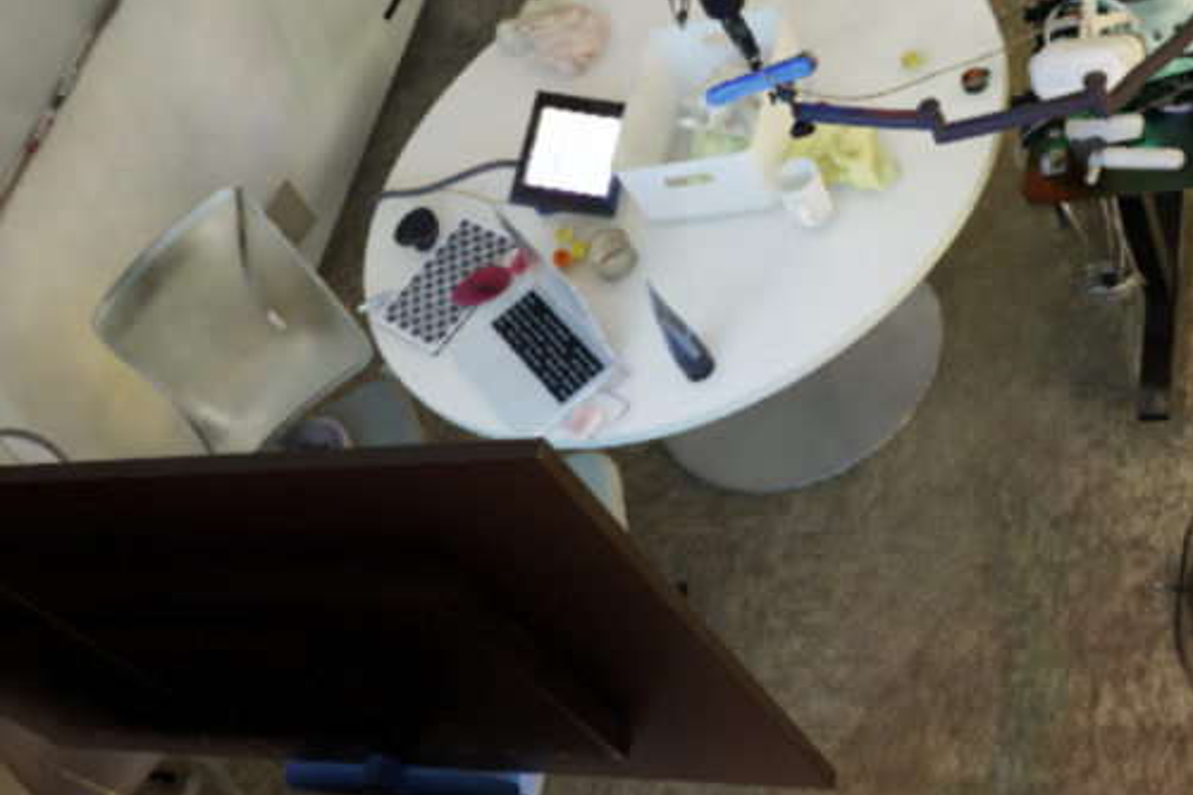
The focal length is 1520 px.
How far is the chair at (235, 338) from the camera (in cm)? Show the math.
True span ≈ 48.7 cm
Edge pixels: (154, 241), (300, 417)
Span in pixels = sqrt((300 - 154)^2 + (417 - 241)^2) = 229 px
Distance from the camera = focal length * true span / span in pixels = 1520 * 48.7 / 229 = 323.2 cm
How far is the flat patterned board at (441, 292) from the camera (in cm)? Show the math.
True span ≈ 29.2 cm
Edge pixels: (403, 338), (498, 228)
Span in pixels = sqrt((498 - 403)^2 + (338 - 228)^2) = 145 px
Distance from the camera = focal length * true span / span in pixels = 1520 * 29.2 / 145 = 306.1 cm
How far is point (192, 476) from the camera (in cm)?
135.3
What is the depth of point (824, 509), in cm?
326.8
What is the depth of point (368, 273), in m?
3.15
